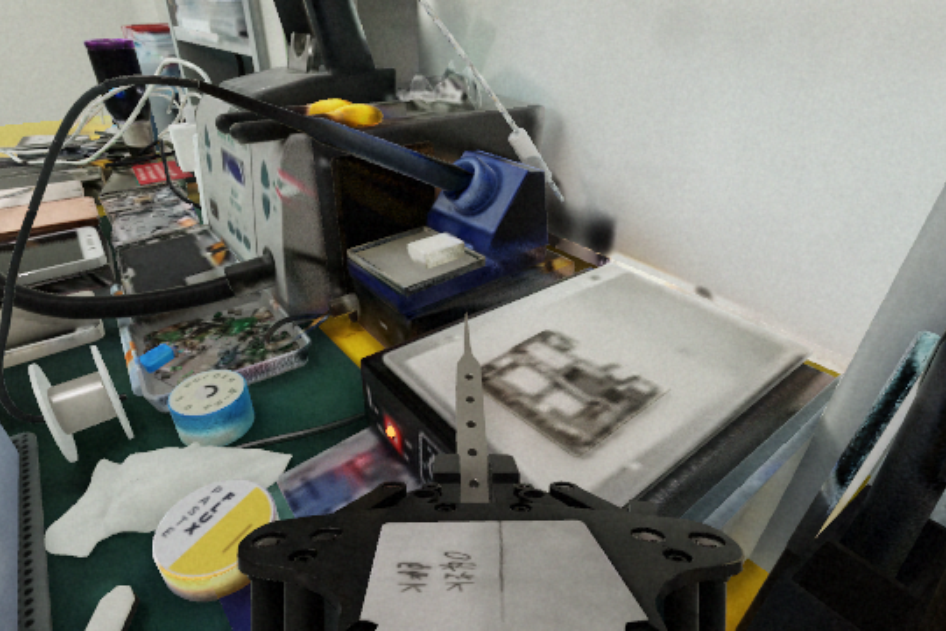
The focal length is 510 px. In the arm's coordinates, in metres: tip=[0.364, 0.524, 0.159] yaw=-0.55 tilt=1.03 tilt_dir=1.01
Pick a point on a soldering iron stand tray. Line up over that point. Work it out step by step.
Soldering iron stand tray: at (410, 281)
Spot straight below the gripper: (468, 611)
Offset right in the picture ~ -0.032 m
Offset up in the picture ~ 0.168 m
Picture right, in the arm's axes = (cos(yaw), sin(yaw)) = (cos(-0.55), sin(-0.55)) = (0.853, -0.523)
Picture up, in the arm's axes = (-sin(yaw), cos(yaw)) = (0.523, 0.853)
Move = offset right * picture right + offset up * picture up = -0.032 * (0.853, -0.523) + 0.168 * (0.523, 0.853) = (0.061, 0.160) m
New position = tip + move = (0.364, 0.524) + (0.061, 0.160) = (0.425, 0.684) m
Distance to move = sqrt(0.061**2 + 0.160**2) = 0.171 m
Lined up to begin with (within 0.02 m)? 0.171 >= 0.02, so no
